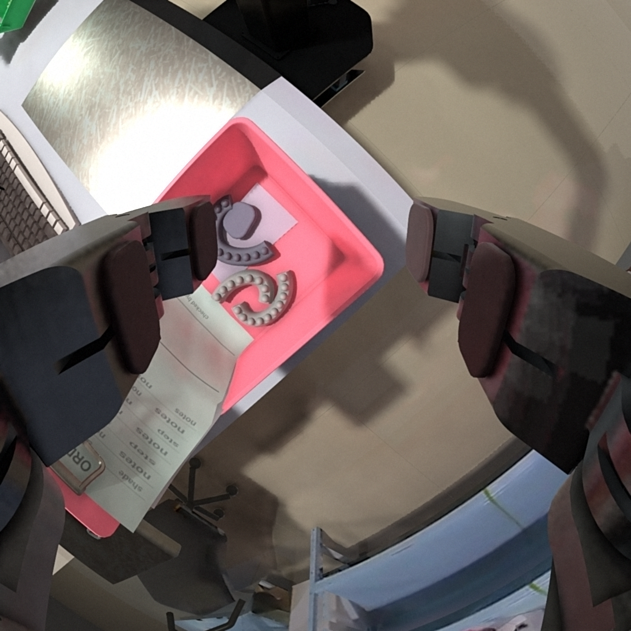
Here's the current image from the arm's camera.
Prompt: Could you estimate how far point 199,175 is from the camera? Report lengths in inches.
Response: 9 in

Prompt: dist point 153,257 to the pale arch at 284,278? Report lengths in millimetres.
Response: 180 mm

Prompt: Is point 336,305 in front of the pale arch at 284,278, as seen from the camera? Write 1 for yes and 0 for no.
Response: 1

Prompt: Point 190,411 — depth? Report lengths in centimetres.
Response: 22 cm

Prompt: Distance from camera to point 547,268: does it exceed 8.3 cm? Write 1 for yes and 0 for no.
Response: 0

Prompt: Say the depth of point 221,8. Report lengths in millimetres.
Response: 683 mm

